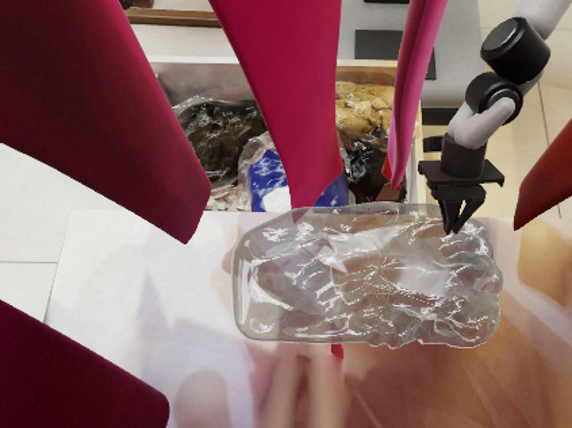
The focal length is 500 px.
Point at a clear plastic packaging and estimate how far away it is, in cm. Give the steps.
Position in the image: (395, 289)
Endpoints: (231, 274), (503, 274)
Size in pixels = 503 - 231 = 272 px
Real size ≈ 37.2 cm
Depth = focal length · real size / size in pixels = 500 · 37.2 / 272 = 68.4 cm
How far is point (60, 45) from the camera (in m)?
0.330
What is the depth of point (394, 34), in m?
1.260
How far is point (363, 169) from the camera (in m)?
1.024
